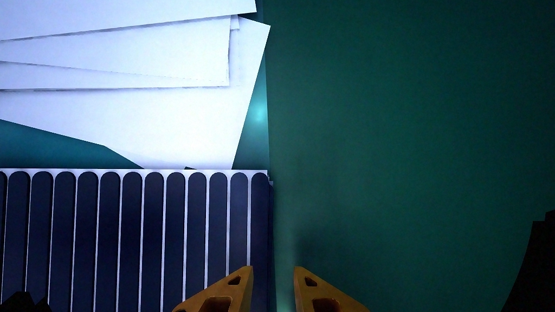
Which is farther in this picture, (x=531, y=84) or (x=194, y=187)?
(x=531, y=84)

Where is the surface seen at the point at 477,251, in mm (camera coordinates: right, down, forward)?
(163, 77, 135)

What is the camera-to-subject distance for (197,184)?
0.386ft

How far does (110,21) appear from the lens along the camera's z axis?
4.67 inches

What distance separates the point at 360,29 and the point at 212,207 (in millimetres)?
182

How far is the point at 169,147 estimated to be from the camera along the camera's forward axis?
124mm

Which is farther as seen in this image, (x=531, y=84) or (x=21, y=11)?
(x=531, y=84)

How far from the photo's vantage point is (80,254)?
4.44 inches

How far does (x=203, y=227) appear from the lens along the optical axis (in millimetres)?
117

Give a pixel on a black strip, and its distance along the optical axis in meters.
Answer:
[258, 295], 0.118 meters

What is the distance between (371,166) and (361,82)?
2.68 inches

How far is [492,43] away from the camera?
0.141m

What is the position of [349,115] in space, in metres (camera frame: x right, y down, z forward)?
(0.058, -0.033, 0.133)

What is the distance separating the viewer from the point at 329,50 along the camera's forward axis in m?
0.134

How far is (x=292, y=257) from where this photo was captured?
128 mm

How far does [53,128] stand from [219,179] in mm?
125

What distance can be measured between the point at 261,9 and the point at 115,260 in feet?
0.698
